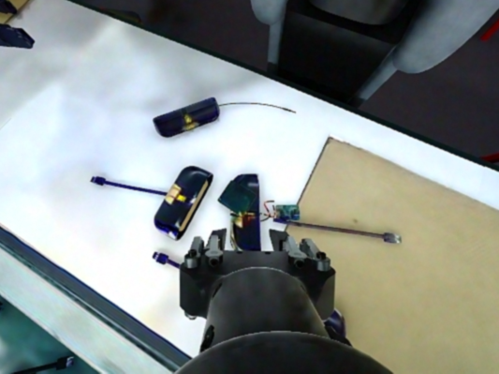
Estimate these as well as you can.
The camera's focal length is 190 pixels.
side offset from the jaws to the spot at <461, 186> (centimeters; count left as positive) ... -29
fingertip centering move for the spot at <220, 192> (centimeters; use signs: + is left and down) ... [+4, -4]
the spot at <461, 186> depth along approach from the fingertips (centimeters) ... 4
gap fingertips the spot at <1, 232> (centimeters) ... 33
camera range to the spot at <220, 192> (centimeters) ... 26
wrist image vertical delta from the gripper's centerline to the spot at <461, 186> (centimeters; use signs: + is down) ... -5
